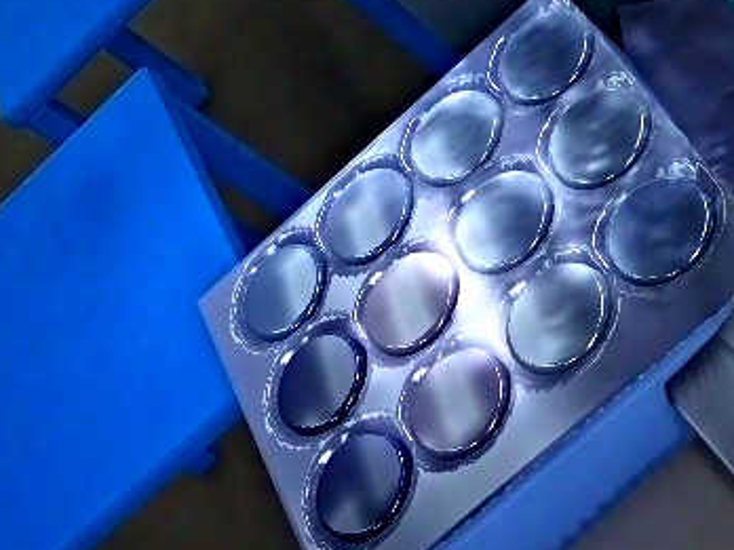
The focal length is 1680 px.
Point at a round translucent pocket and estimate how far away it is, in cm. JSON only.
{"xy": [576, 317], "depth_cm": 86.7}
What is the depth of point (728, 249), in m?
0.830
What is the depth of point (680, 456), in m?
0.857
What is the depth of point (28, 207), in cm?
165.6
